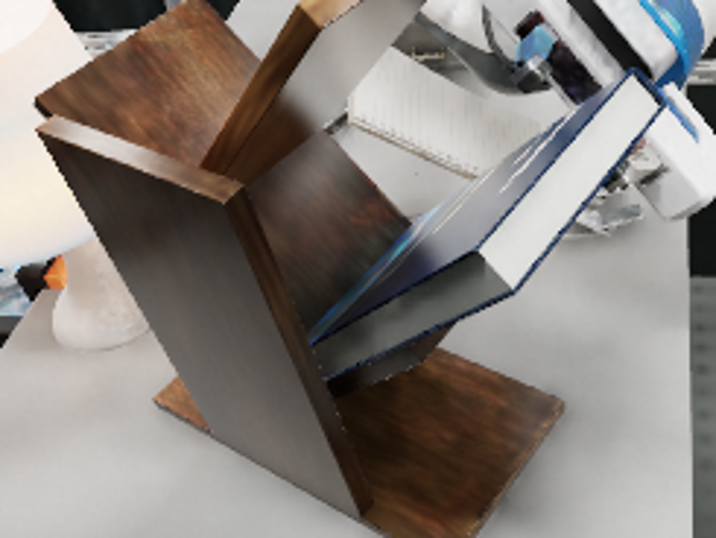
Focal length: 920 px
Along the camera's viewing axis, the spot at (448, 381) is 711 millimeters out.
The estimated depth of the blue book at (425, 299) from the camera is 442 millimeters.
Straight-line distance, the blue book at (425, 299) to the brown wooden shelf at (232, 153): 124 millimeters.
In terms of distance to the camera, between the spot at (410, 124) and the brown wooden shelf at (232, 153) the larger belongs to the spot at (410, 124).
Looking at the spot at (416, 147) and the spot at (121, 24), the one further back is the spot at (121, 24).
